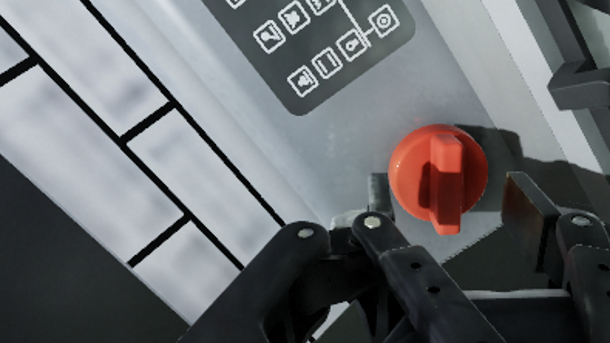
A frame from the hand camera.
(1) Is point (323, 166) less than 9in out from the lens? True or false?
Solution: True.
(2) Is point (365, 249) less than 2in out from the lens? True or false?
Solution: False.
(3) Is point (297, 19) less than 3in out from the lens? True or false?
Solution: False.
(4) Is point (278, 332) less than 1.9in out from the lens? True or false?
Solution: False.
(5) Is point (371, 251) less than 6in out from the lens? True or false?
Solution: True.
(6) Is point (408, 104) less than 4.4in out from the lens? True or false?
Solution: False.
